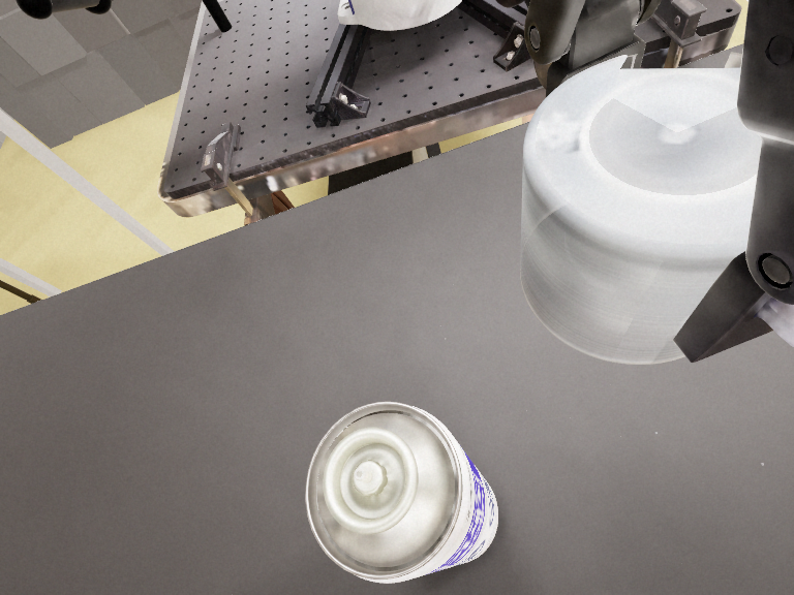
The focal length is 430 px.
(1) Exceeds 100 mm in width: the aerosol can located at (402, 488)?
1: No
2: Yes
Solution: 1
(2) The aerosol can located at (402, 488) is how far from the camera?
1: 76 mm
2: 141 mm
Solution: 2
